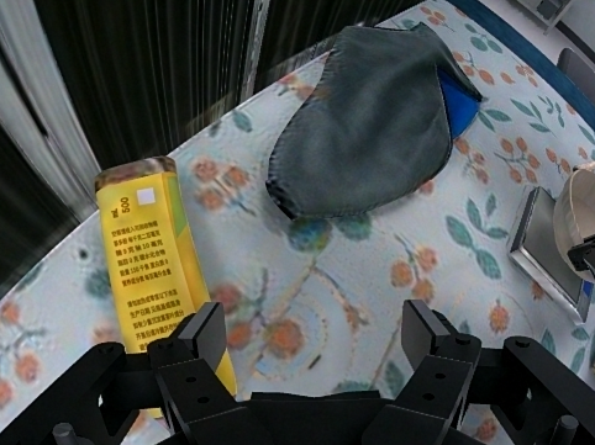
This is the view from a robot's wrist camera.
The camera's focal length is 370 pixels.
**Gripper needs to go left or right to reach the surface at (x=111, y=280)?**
Should be left.

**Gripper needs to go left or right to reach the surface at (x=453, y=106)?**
From what I can see, right.

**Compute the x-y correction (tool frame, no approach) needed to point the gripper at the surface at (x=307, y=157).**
About 0.3 centimetres to the left and 7.2 centimetres up.

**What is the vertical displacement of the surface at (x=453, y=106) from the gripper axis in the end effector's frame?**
13.9 centimetres up relative to the gripper axis.

